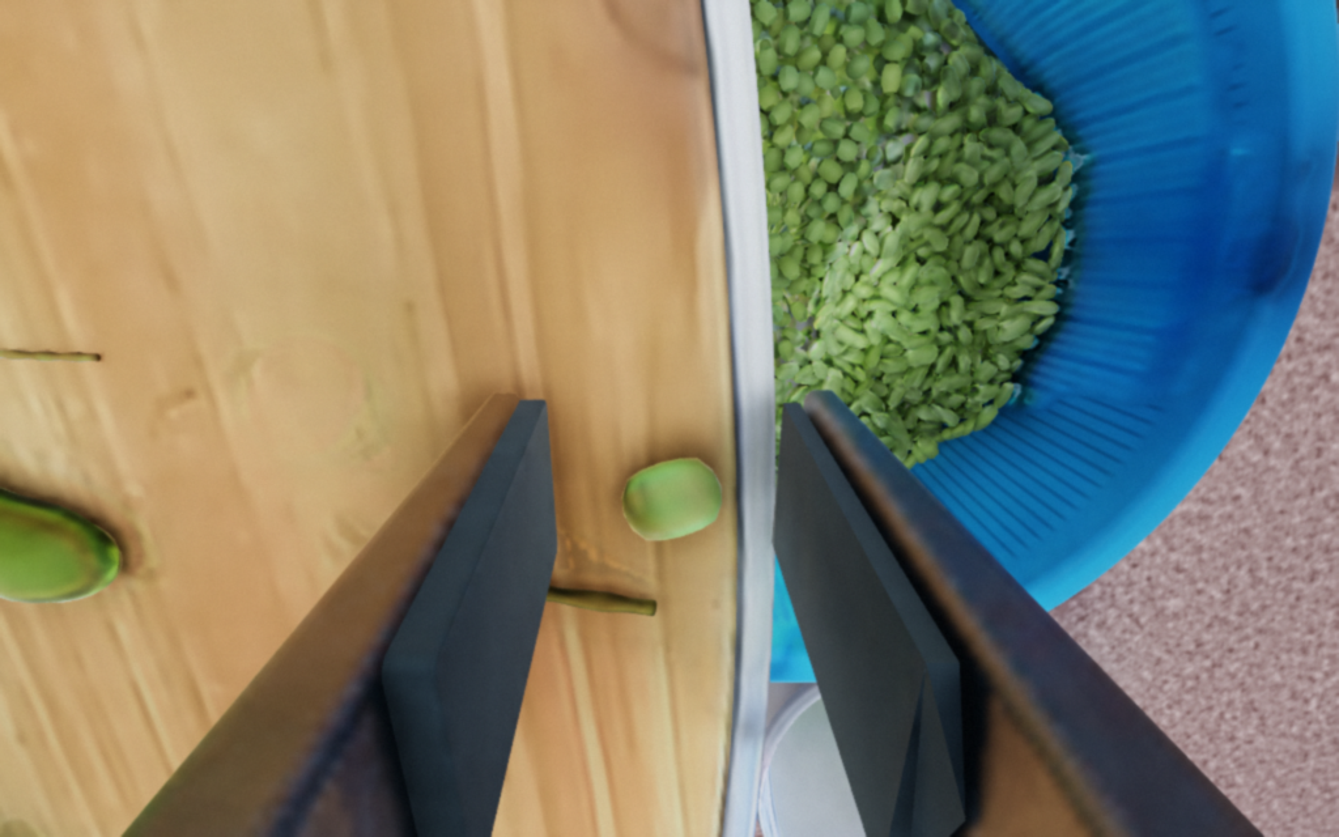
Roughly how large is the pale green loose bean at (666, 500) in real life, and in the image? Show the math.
Actual size ≈ 1.3 cm
Edge pixels: (623, 511), (720, 487)
Size in the image = sqrt((720 - 623)^2 + (511 - 487)^2) = 100 px
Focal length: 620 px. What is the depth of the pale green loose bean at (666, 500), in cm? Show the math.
Distance = focal length * actual size / size in the image = 620 * 1.3 / 100 = 8.1 cm
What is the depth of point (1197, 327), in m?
0.292
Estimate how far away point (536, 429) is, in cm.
6.8
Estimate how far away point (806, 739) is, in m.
0.844
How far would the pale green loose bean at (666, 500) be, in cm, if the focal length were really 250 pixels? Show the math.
Distance = focal length * actual size / size in the image = 250 * 1.3 / 100 = 3.2 cm
